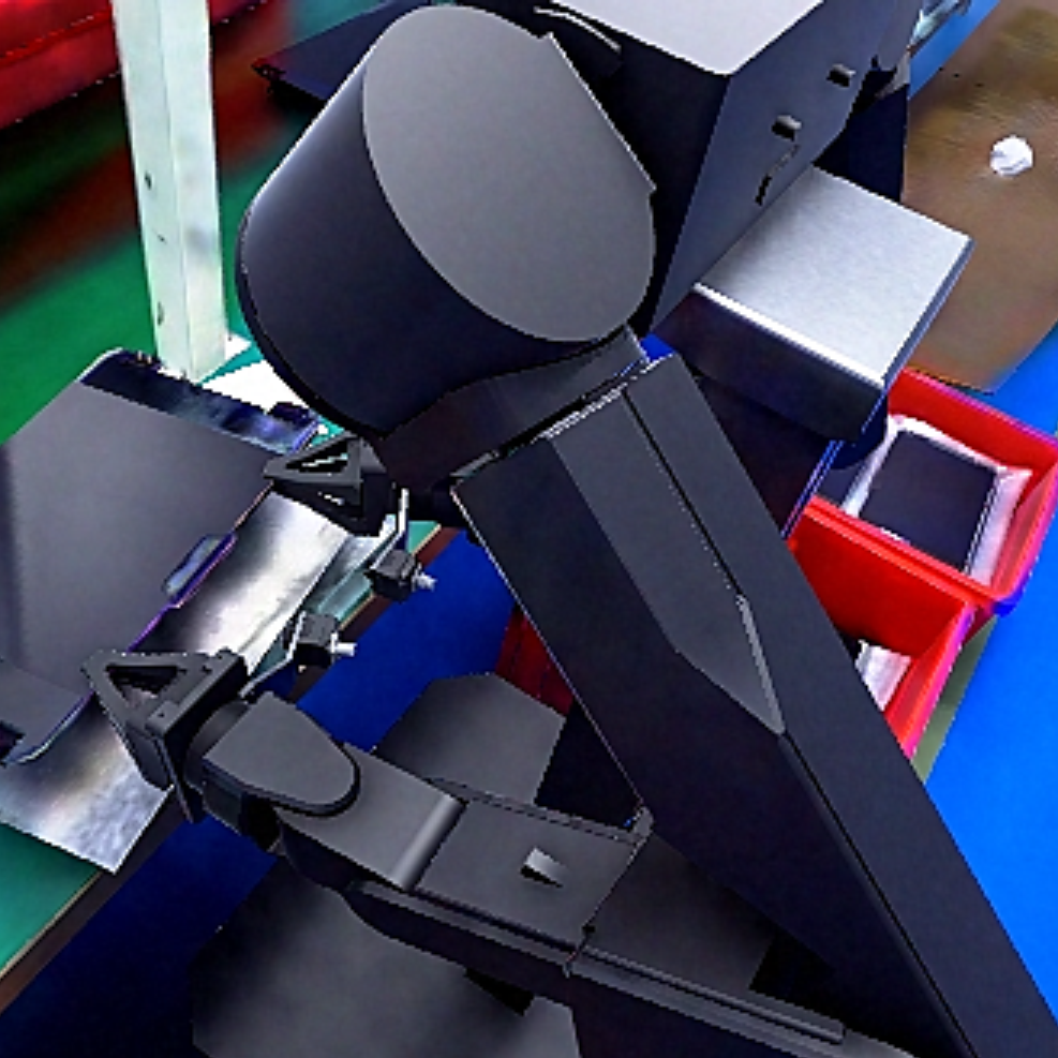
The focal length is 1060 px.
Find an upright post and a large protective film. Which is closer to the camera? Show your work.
Upright post: pixel (181, 316), depth ≈ 91.5 cm
Large protective film: pixel (69, 574), depth ≈ 68.9 cm
Compare the depths: 68.9 < 91.5
Answer: large protective film
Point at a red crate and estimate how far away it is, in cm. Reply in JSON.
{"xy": [1033, 522], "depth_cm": 179.1}
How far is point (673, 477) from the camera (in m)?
0.356
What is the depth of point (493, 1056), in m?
1.179
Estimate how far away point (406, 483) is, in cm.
40.7
